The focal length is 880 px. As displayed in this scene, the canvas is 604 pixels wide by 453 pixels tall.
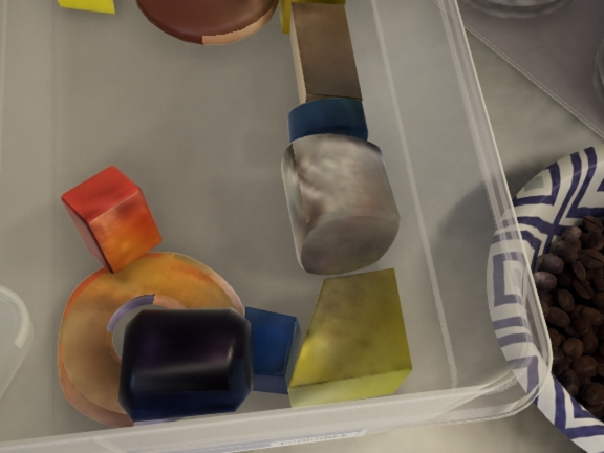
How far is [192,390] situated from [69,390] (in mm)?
73

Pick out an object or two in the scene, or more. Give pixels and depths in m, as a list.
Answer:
- wooden block (323,56): 0.423 m
- yellow wedge (337,339): 0.354 m
- red-orange block (114,237): 0.373 m
- silvery-grey cylinder (358,221): 0.361 m

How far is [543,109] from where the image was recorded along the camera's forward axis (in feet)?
1.471

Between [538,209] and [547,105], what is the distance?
0.312 feet

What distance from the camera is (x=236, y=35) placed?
444mm

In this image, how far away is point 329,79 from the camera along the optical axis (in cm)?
41.7

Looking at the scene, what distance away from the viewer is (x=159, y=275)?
1.262ft

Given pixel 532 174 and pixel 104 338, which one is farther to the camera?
pixel 532 174

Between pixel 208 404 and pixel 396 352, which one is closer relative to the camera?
pixel 208 404

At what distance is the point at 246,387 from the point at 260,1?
213 millimetres

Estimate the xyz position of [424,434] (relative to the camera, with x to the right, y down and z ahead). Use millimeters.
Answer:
(51, 87, 368)

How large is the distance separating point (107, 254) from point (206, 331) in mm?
82

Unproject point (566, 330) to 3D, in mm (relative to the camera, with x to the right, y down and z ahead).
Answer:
(112, 44, 374)

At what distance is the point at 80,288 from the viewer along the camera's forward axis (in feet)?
1.267

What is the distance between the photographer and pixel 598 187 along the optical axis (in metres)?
0.394

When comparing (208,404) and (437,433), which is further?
(437,433)

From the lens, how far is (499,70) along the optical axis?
18.10 inches

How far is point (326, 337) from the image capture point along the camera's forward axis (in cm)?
35.5
